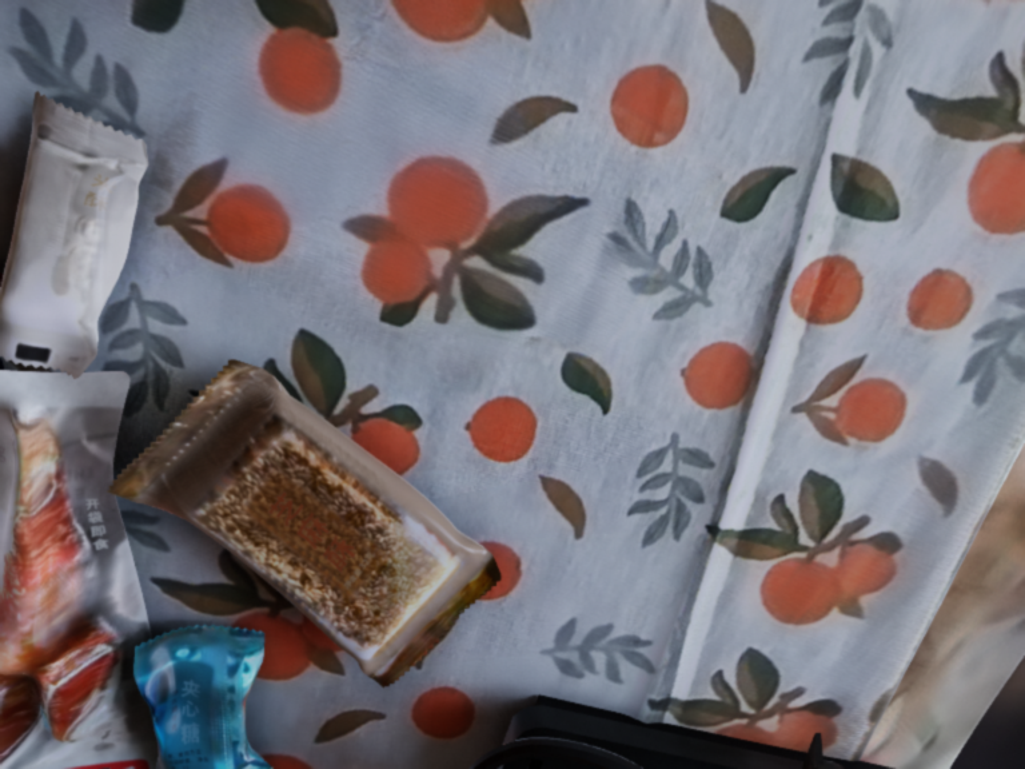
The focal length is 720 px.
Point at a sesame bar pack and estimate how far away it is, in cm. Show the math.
Pixel: (280, 465)
Edges: (174, 421), (444, 634)
Span in the image = sqrt((444 - 174)^2 + (634 - 421)^2) = 344 px
Physical span ≈ 10.3 cm
Depth = focal length * physical span / span in the image = 720 * 10.3 / 344 = 21.6 cm
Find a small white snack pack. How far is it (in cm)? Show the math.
Pixel: (44, 329)
Edges: (49, 366), (93, 118)
Span in the image = sqrt((93 - 49)^2 + (366 - 118)^2) = 252 px
Physical span ≈ 6.7 cm
Depth = focal length * physical span / span in the image = 720 * 6.7 / 252 = 19.1 cm
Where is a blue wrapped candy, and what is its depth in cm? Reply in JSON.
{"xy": [194, 697], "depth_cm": 23.4}
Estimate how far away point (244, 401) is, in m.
0.205
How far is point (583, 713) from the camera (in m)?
0.250
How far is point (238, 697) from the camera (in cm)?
23.3
